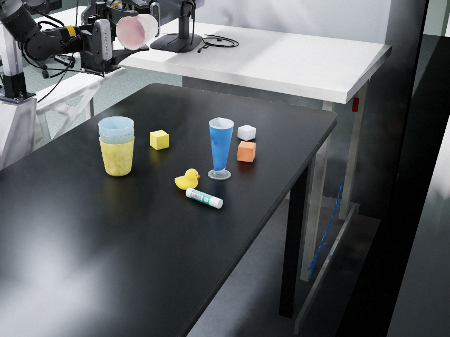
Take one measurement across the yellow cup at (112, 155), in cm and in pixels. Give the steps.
Actual size ≈ 6.5 cm
Endpoints: (102, 156), (132, 155)
Apparent size = sqrt((132 - 102)^2 + (156 - 155)^2) = 30 px
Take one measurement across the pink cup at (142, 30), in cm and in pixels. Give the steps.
Actual size ≈ 9.8 cm
Endpoints: (116, 35), (158, 28)
Apparent size = sqrt((158 - 116)^2 + (35 - 28)^2) = 43 px
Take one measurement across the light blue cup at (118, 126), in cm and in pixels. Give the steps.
Actual size ≈ 7.3 cm
Endpoints: (98, 126), (133, 126)
Apparent size = 133 - 98 = 35 px
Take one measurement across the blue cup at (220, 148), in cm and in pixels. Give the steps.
Actual size ≈ 13.5 cm
Endpoints: (219, 180), (221, 118)
Apparent size = sqrt((221 - 219)^2 + (180 - 118)^2) = 62 px
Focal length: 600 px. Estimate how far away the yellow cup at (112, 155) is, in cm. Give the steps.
Depth = focal length * actual size / apparent size = 600 * 6.5 / 30 = 130.0 cm
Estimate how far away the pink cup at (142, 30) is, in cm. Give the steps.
Depth = focal length * actual size / apparent size = 600 * 9.8 / 43 = 136.7 cm
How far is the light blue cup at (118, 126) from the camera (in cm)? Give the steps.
Depth = focal length * actual size / apparent size = 600 * 7.3 / 35 = 125.1 cm
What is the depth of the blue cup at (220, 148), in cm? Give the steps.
Depth = focal length * actual size / apparent size = 600 * 13.5 / 62 = 130.6 cm
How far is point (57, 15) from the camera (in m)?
2.596
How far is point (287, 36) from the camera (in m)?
2.265
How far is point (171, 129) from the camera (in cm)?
156.2
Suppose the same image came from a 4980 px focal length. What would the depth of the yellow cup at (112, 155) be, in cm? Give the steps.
Depth = focal length * actual size / apparent size = 4980 * 6.5 / 30 = 1079.0 cm
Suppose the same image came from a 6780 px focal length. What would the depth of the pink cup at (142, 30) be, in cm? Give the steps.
Depth = focal length * actual size / apparent size = 6780 * 9.8 / 43 = 1545.2 cm
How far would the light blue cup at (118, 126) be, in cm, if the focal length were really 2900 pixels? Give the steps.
Depth = focal length * actual size / apparent size = 2900 * 7.3 / 35 = 604.9 cm
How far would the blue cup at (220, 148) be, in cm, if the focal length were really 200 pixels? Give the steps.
Depth = focal length * actual size / apparent size = 200 * 13.5 / 62 = 43.5 cm
